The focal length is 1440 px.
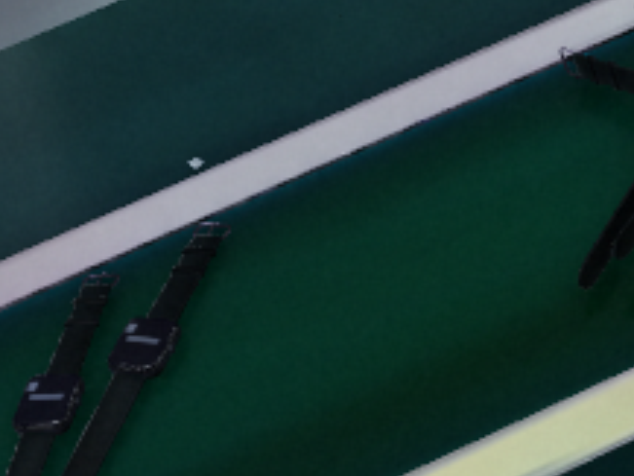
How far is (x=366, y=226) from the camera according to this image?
2.953 ft

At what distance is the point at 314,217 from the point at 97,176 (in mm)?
177

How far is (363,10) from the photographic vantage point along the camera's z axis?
3.494 feet

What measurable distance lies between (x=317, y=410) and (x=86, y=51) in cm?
44.0

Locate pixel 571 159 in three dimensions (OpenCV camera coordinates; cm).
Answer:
(15.9, -4.9, 89.3)

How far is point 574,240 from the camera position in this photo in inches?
33.18

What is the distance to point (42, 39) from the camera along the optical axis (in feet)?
3.788

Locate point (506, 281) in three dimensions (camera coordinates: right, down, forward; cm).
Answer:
(11.1, 2.6, 83.4)

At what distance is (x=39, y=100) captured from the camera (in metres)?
1.094

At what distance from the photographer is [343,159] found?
3.123 ft

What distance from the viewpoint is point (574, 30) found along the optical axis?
977mm

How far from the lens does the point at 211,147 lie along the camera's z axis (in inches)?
39.22

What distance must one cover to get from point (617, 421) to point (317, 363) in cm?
18.1

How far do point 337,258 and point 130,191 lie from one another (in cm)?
17.7

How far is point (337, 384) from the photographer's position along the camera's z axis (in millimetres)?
814

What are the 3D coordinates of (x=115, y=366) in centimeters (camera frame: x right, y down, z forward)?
(-11.9, 7.6, 85.6)
